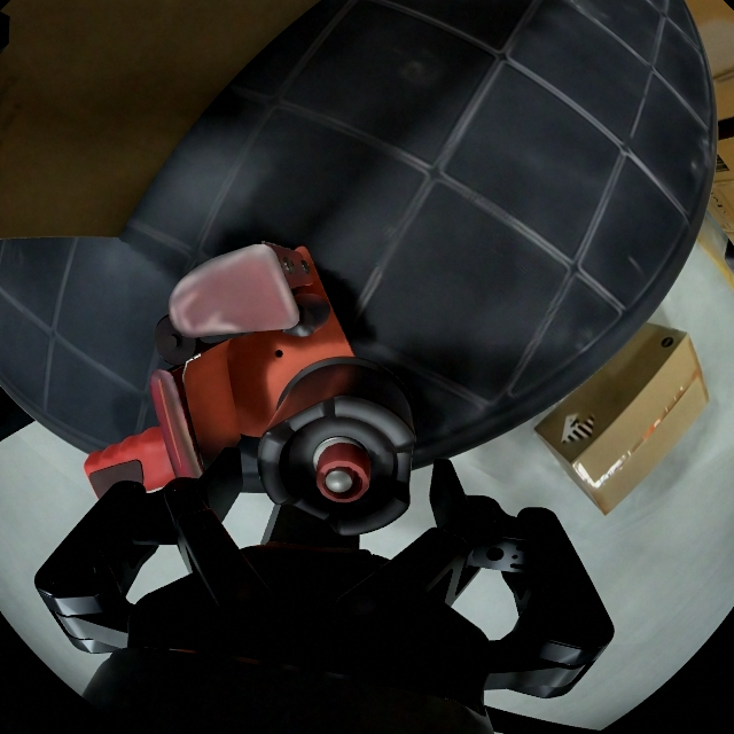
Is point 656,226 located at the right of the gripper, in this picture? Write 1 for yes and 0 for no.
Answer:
1
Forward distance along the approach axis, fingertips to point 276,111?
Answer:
4 cm
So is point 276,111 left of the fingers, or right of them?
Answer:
left
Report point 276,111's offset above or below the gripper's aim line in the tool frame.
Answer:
19 cm up
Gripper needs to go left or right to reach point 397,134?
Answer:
right
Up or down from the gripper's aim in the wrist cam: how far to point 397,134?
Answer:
17 cm up
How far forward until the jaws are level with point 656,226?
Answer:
4 cm
